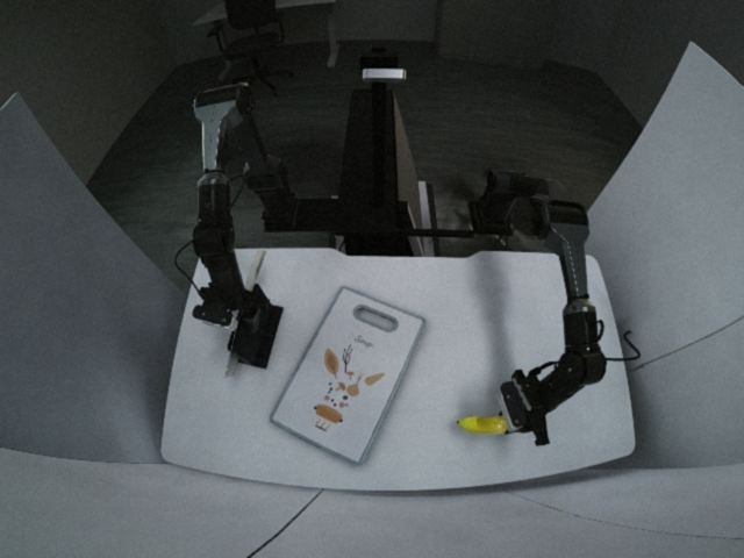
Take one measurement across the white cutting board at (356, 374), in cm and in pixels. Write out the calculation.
Real size ≈ 22.4 cm
Endpoints: (305, 350), (395, 394)
Apparent size = √((395 - 305)² + (394 - 350)²) = 100 px
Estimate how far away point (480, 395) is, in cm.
68.7
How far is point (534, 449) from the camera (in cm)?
61.9
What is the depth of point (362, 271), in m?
0.843
